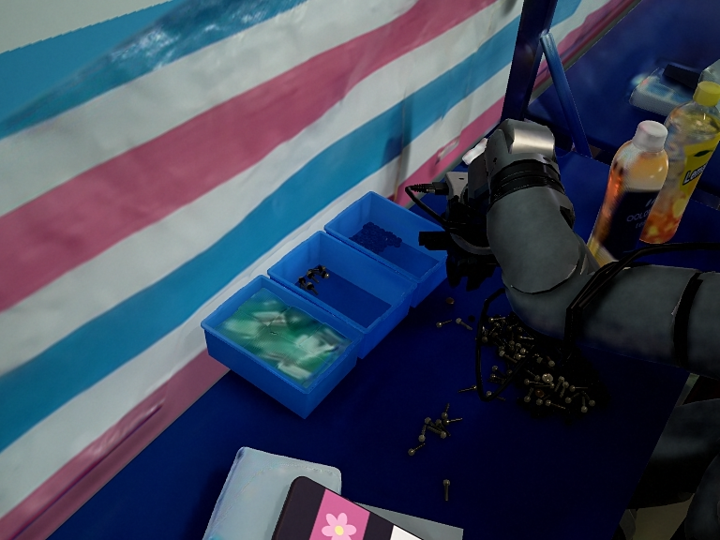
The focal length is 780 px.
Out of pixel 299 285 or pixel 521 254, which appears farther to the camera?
pixel 299 285

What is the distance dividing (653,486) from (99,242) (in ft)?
2.330

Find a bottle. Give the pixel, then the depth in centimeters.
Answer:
[644,183], 81.4 centimeters

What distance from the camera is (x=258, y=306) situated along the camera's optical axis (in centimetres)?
81.7

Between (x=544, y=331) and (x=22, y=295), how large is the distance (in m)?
0.397

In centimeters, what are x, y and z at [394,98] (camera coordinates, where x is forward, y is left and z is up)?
(97.7, -4.3, 21.3)

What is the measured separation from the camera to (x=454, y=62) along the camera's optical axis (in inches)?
42.17

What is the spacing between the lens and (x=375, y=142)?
98.0cm

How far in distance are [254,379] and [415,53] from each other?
45.8cm

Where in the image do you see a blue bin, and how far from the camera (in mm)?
(269,377), 756 mm

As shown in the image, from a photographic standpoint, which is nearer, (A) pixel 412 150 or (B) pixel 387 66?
(B) pixel 387 66

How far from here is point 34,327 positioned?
2.050ft

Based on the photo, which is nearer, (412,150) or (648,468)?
(648,468)

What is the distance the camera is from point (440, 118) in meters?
1.119

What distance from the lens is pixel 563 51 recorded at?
150.0 centimetres

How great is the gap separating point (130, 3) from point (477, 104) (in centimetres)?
73.8

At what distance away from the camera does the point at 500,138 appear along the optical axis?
668 millimetres

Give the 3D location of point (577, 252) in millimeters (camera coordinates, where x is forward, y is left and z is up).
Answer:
(565, -156, 12)

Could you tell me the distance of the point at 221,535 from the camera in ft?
2.022
